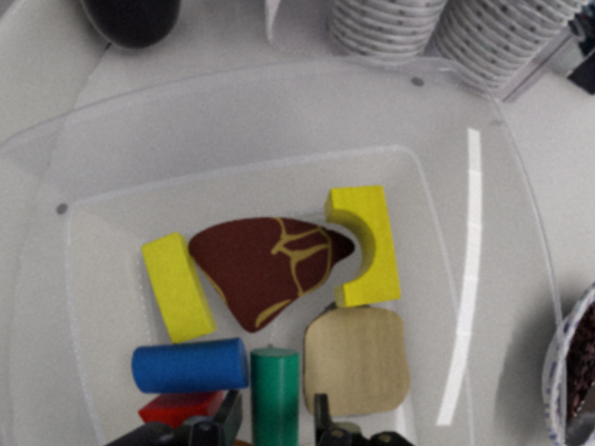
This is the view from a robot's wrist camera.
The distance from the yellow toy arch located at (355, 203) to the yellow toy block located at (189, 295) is 10.4 cm.
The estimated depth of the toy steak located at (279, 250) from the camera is 17.6 cm.
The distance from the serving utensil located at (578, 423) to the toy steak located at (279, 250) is 26.6 cm.
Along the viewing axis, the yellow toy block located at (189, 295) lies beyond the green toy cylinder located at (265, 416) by 2.3 cm.
